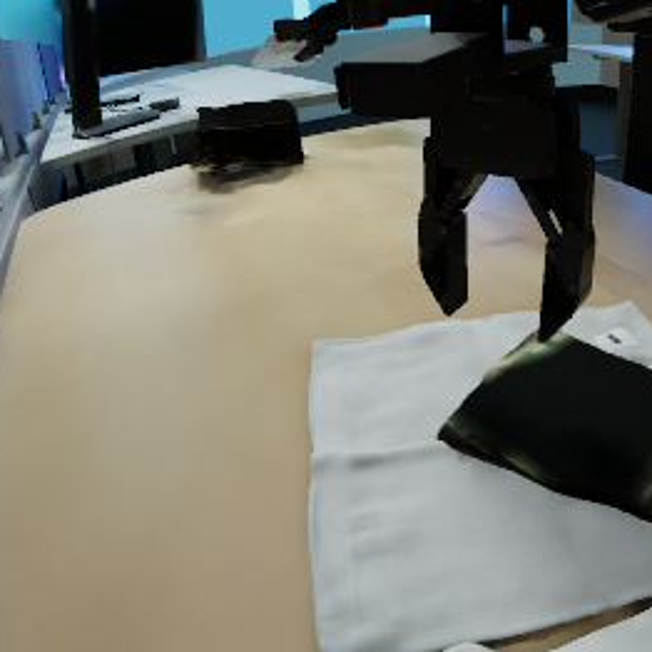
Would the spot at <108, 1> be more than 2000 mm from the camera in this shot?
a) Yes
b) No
b)
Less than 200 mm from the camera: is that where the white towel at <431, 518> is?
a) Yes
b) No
b)
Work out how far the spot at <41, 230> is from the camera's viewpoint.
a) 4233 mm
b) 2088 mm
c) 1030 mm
c)
